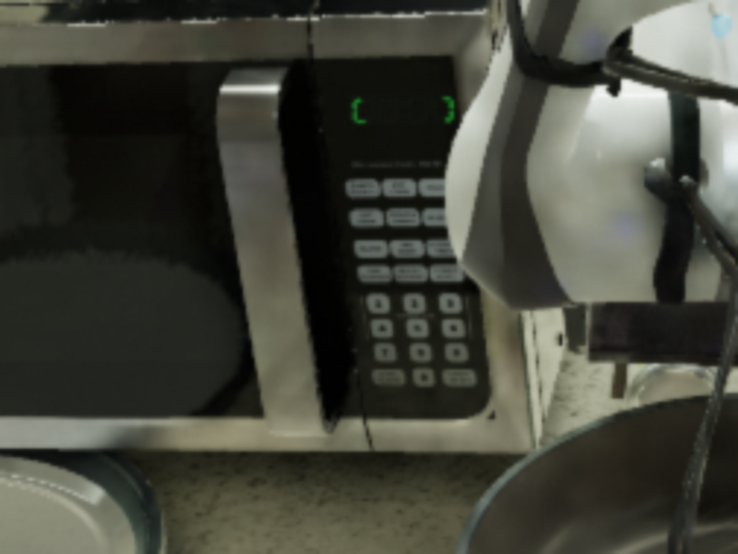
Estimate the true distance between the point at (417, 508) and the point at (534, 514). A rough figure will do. That's roughly 0.10 metres.
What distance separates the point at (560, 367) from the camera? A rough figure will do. Somewhere near 1.30 metres.
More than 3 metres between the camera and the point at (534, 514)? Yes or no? no
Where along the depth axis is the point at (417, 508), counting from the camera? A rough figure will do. Estimated at 1.20 metres.
